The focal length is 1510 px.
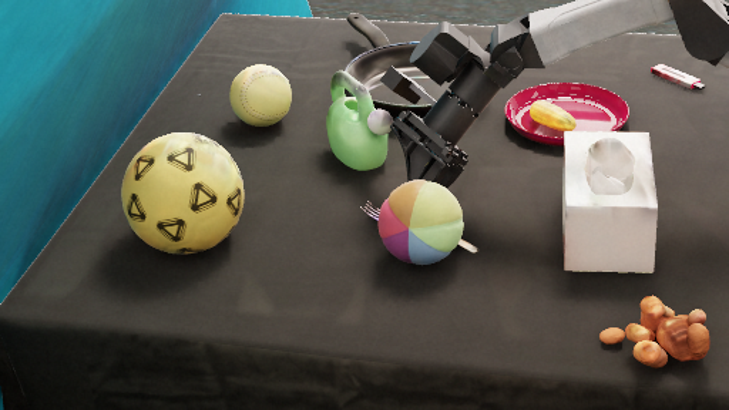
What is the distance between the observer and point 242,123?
7.683 feet

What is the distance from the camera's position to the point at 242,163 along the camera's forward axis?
223.1 centimetres

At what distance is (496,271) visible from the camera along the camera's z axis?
6.402ft

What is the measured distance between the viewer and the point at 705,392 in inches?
67.68

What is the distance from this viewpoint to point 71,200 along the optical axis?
216.8 centimetres

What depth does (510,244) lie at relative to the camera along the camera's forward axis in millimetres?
2006

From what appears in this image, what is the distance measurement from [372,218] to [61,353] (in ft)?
1.510

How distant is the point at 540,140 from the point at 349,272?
0.426 meters

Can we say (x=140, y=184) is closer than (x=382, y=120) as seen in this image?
Yes

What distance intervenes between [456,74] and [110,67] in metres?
0.515

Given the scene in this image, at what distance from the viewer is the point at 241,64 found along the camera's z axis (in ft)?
8.289

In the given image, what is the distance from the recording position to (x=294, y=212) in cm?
210.0

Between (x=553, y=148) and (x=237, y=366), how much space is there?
64.1 centimetres

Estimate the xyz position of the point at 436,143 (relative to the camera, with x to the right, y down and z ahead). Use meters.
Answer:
(0.096, -0.082, 2.010)

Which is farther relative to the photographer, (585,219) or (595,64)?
(595,64)

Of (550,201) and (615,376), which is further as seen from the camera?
(550,201)

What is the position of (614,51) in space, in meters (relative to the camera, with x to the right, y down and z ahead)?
(0.415, -0.254, 2.510)
